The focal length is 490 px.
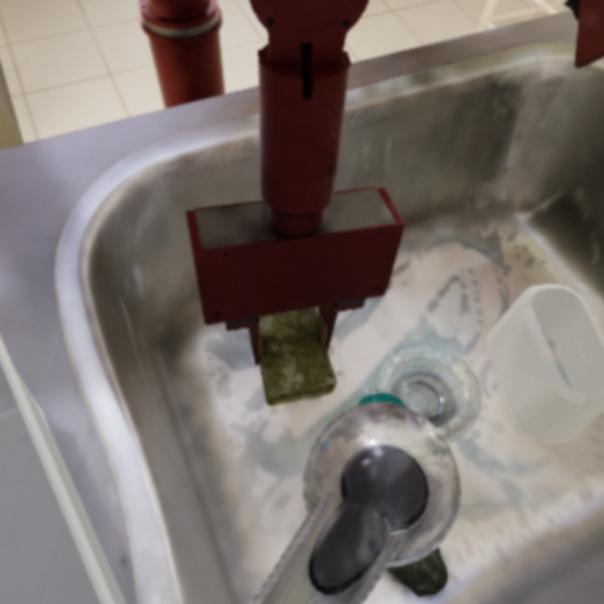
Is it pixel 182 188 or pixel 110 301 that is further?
pixel 182 188

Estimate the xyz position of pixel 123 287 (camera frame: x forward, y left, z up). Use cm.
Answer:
(45.0, 16.3, 1.3)

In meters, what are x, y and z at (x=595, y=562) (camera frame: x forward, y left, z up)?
(0.416, -0.252, -0.223)

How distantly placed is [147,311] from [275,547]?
0.881 feet

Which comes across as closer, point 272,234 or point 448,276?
point 272,234

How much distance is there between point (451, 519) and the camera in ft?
0.522

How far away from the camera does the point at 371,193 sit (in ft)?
1.149

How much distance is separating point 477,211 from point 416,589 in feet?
1.543

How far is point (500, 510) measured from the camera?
49.1 centimetres

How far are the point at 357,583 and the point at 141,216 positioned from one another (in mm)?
362

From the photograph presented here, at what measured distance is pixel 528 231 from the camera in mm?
665

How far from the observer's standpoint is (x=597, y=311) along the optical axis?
60.7 centimetres

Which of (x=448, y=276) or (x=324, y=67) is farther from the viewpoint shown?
(x=448, y=276)

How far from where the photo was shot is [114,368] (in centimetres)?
33.1

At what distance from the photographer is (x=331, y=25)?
23.1 centimetres

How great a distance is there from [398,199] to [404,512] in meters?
0.495

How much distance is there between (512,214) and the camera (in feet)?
2.221
